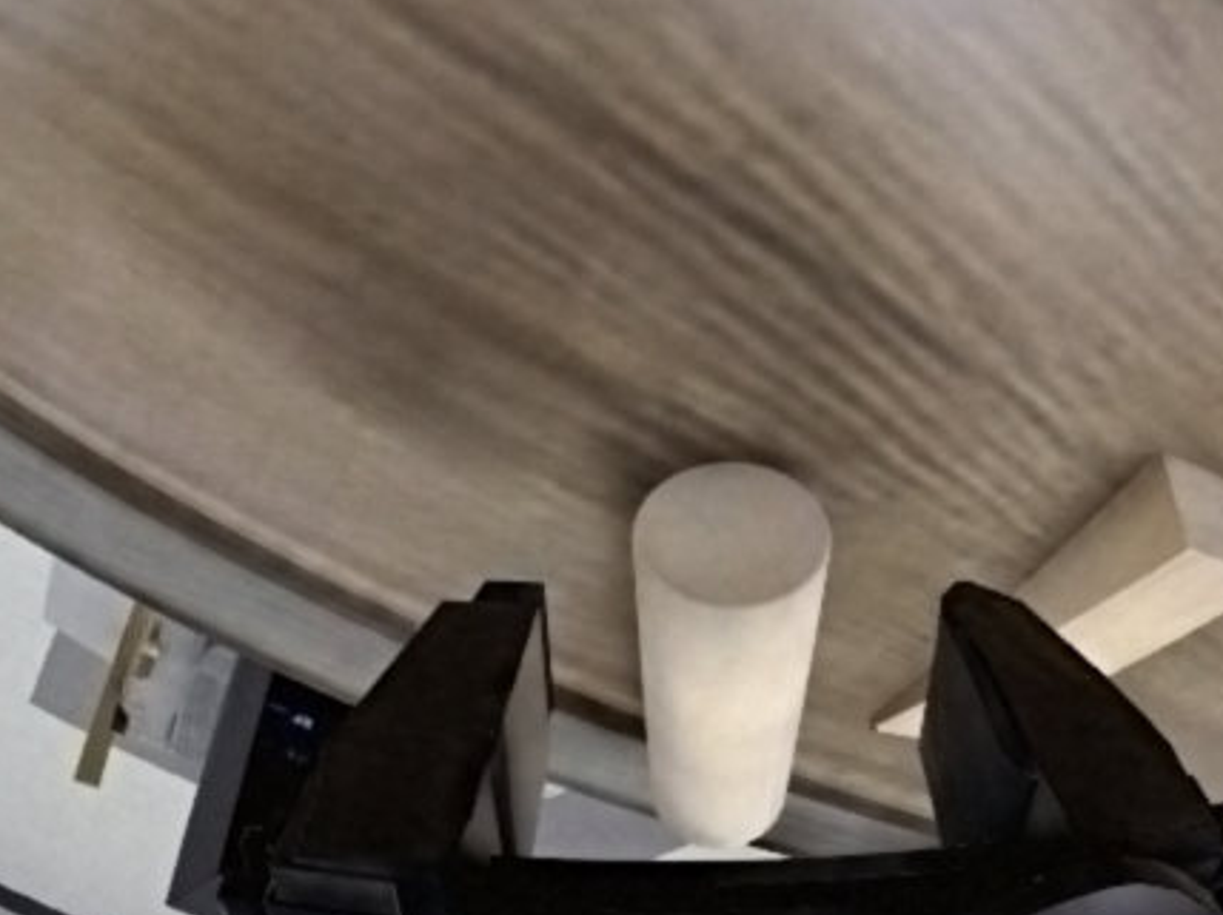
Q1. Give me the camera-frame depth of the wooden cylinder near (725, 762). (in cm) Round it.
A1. Approx. 15 cm.

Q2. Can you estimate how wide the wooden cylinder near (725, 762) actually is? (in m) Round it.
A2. Approx. 0.03 m.

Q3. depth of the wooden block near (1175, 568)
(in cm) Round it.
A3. Approx. 14 cm.

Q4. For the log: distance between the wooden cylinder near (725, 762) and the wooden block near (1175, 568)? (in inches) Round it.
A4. Approx. 3 in.

